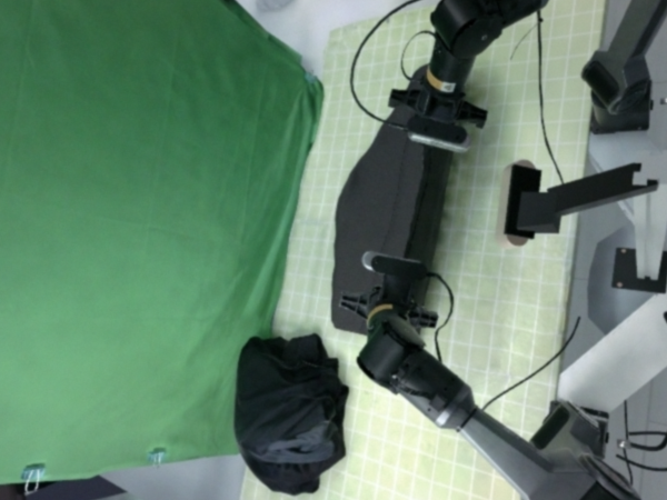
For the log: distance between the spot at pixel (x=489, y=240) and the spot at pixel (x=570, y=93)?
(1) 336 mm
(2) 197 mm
(1)
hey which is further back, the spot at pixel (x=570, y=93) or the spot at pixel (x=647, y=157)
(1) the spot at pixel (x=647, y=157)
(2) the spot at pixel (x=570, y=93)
(2)
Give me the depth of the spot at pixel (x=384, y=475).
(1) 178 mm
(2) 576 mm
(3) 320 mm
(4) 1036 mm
(4)
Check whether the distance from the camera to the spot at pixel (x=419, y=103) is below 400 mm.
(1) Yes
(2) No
(2)
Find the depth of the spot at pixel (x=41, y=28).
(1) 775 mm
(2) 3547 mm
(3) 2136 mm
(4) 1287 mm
(1)
